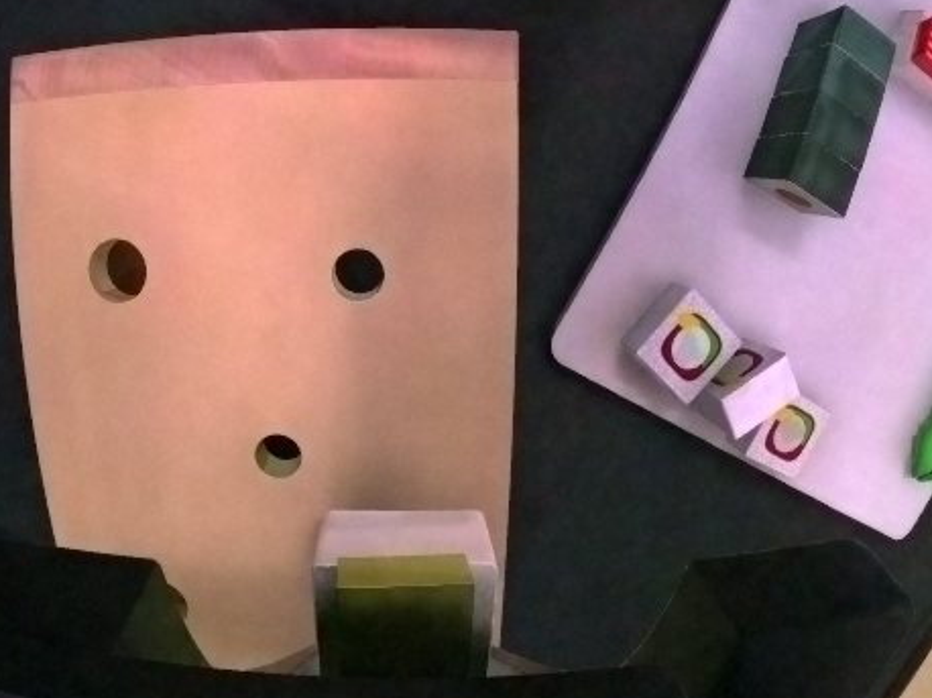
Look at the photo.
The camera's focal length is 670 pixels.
Please estimate the fingertips' distance from the dark green seaweed roll near (857,41). (in cm) Number only.

28.9

